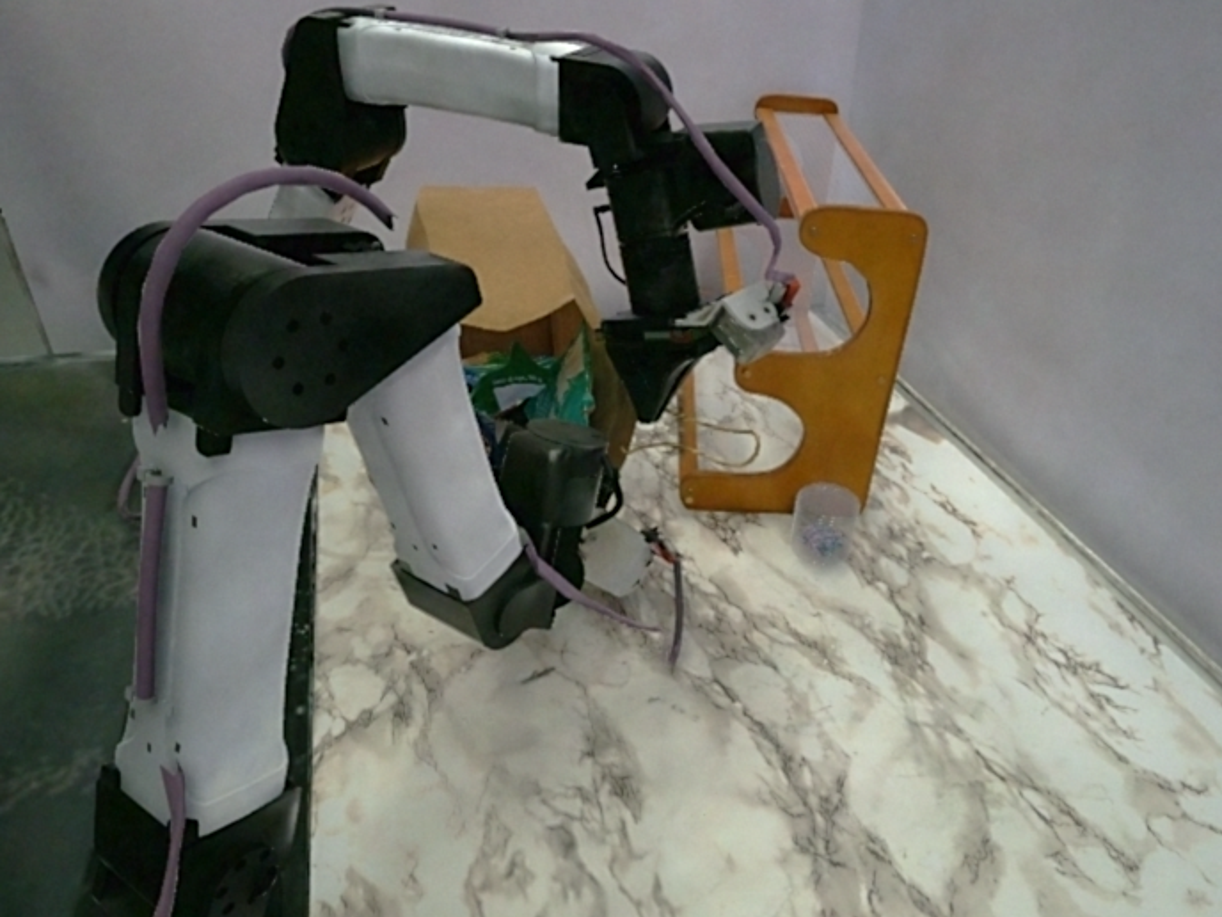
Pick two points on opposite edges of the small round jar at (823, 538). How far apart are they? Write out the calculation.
Real span ~ 5.7 cm
Opposite edges: (790, 534), (851, 543)
Apparent span = sqrt((851 - 790)**2 + (543 - 534)**2) = 62 px
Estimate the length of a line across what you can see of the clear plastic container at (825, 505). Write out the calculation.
Real span ~ 5.9 cm
Opposite edges: (795, 505), (859, 505)
Apparent span = 859 - 795 = 64 px
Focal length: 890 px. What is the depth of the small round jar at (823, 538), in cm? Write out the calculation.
Depth = focal length * real span / apparent span = 890 * 5.7 / 62 = 81.8 cm
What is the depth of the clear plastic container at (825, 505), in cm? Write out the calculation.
Depth = focal length * real span / apparent span = 890 * 5.9 / 64 = 82.0 cm
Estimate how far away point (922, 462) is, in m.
1.01
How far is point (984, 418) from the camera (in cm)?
105.9
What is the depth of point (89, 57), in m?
0.97
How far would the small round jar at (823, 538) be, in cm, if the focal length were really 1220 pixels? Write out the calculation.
Depth = focal length * real span / apparent span = 1220 * 5.7 / 62 = 112.2 cm
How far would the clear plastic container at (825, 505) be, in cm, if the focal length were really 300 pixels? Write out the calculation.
Depth = focal length * real span / apparent span = 300 * 5.9 / 64 = 27.7 cm
